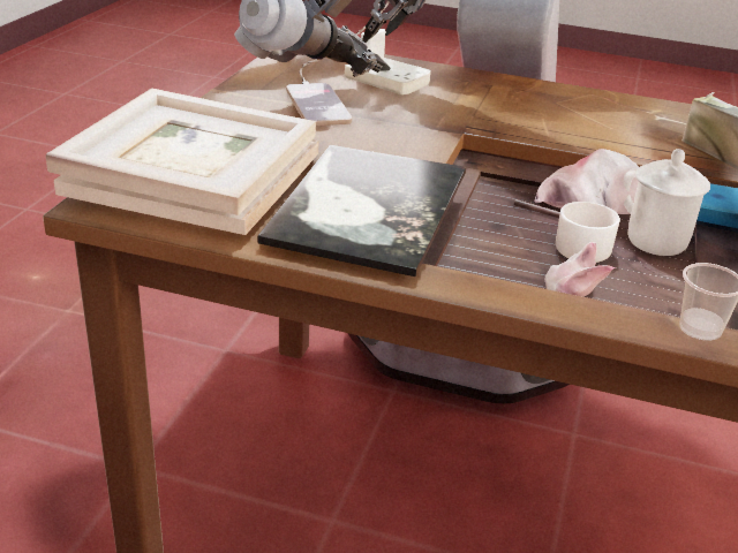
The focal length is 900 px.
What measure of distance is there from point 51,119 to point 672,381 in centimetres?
263.3

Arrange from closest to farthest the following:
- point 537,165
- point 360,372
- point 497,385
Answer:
point 537,165, point 497,385, point 360,372

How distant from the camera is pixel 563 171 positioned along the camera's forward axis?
130.5 cm

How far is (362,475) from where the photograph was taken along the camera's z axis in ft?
5.765

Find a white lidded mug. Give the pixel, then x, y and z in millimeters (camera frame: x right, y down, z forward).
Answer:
(661, 216), at (379, -78, 1163)

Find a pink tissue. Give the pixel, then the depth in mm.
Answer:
[585, 270], 1056 mm

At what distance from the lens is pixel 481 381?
6.197 feet

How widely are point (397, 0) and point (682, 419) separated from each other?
1099mm

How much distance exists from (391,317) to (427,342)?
0.172 ft

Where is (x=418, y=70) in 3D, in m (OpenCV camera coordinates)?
(0.086, -0.360, 1.581)

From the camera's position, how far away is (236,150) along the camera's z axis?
1.200 meters

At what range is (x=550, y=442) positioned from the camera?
186.3 cm

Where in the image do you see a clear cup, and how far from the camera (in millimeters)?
(706, 282), 986 millimeters

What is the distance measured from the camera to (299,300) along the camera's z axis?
3.617 feet

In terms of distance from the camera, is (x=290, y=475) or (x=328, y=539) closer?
(x=328, y=539)

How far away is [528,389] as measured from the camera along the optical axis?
190.9 centimetres

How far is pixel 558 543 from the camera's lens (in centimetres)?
163.6

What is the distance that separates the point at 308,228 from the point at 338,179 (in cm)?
14.4

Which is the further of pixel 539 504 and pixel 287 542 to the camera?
pixel 539 504

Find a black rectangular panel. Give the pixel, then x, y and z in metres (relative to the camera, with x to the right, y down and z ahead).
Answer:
[324,219], at (-0.054, -0.070, 1.111)

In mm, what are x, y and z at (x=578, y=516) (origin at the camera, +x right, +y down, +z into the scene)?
(394, 453, 1693)
